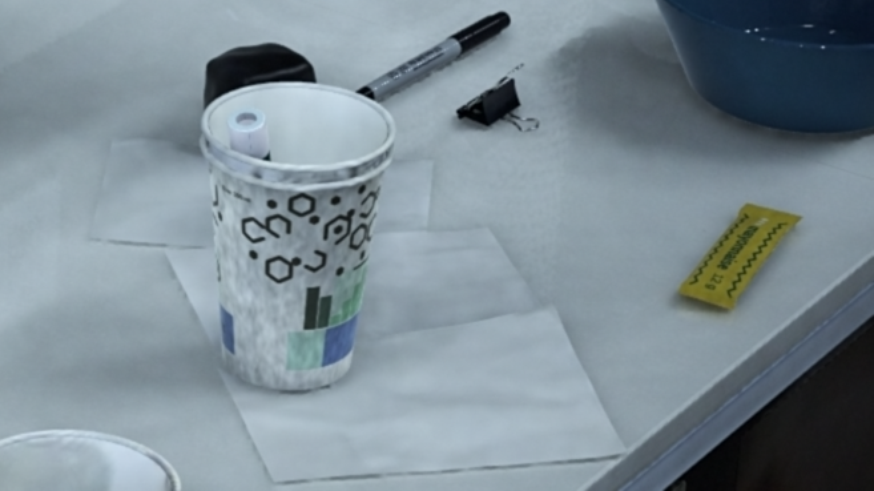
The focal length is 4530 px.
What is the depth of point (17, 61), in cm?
242.5
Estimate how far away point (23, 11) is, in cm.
248.5
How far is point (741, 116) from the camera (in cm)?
238.2
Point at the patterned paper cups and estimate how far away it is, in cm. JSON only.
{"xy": [269, 248], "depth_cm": 206.7}
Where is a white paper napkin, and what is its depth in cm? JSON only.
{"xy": [526, 378], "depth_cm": 211.5}
